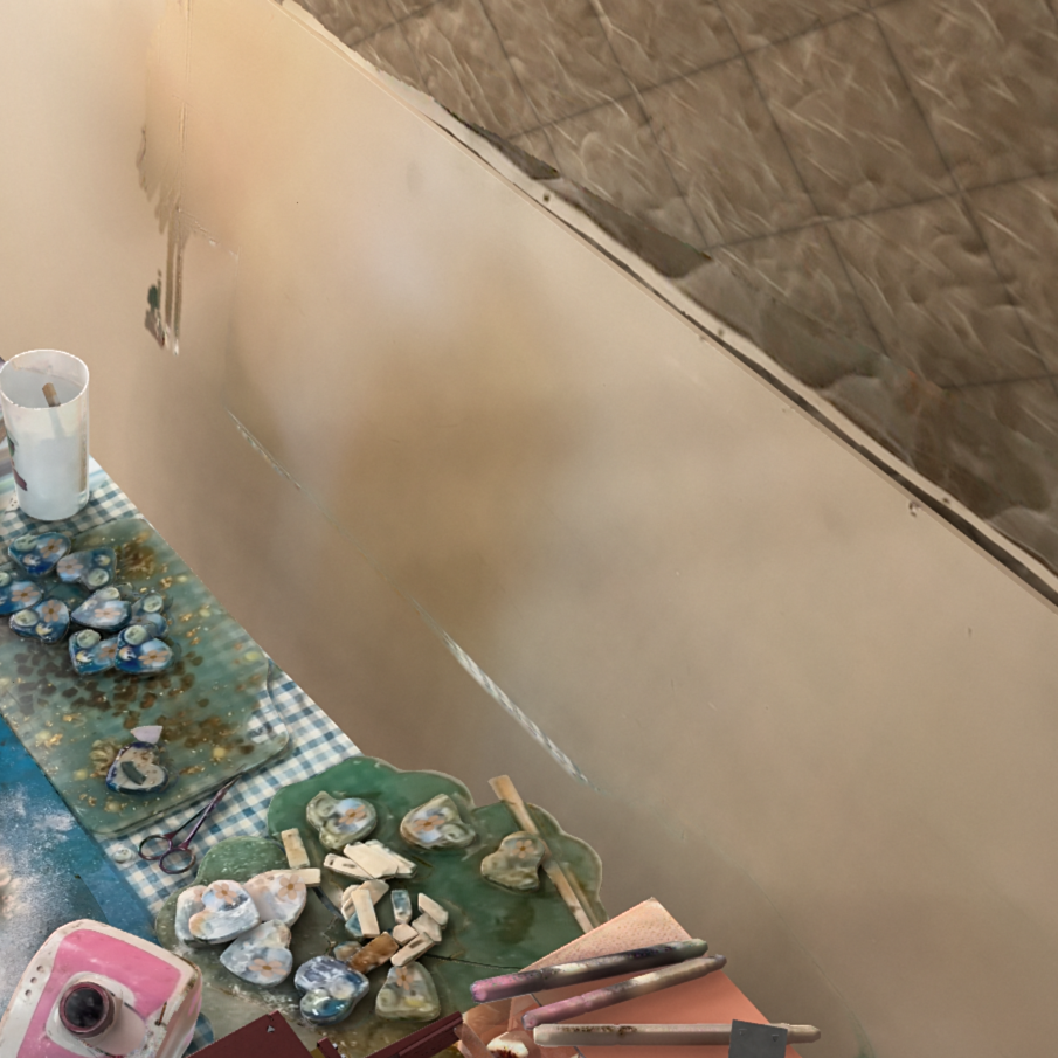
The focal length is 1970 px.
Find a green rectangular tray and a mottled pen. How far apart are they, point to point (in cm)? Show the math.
Green rectangular tray: at (228, 707), depth ≈ 157.0 cm
Mottled pen: at (506, 988), depth ≈ 109.8 cm
Offset in the image plane ≈ 22.0 cm
Depth offset = 157.0 - 109.8 = 47.2 cm
Straight-line distance = √(offset in the image plane² + depth offset²) = √(22.0² + 47.2²) = 52.1 cm
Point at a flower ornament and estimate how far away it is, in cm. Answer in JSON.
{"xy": [443, 828], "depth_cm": 147.8}
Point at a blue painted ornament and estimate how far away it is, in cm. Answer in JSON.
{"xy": [20, 595], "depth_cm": 164.8}
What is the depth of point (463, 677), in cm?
179.0
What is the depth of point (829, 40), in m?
1.211
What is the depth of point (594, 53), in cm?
140.7
